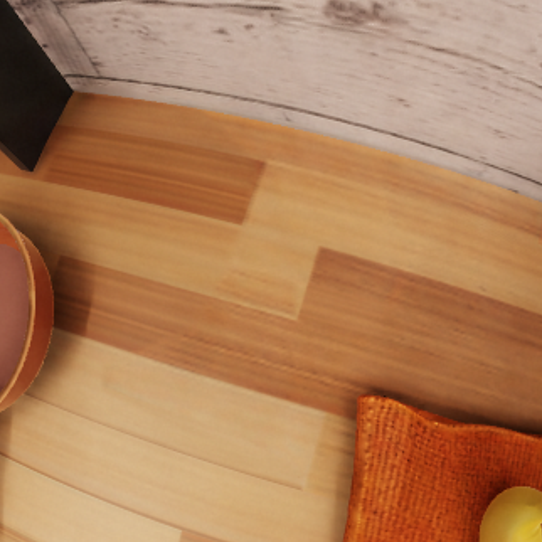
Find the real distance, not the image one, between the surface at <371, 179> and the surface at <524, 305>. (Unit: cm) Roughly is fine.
8 cm.

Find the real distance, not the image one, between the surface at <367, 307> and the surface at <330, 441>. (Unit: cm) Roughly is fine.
5 cm.

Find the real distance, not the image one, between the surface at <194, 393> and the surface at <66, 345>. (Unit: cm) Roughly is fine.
6 cm.

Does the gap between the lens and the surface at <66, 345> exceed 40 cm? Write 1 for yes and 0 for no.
0

